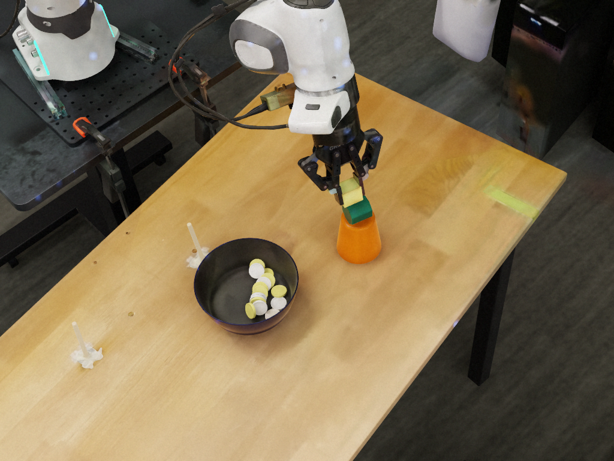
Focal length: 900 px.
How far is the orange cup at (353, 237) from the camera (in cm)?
152.1
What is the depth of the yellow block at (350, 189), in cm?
147.6
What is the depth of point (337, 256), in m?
1.552
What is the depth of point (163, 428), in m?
1.379
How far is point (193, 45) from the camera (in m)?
1.790
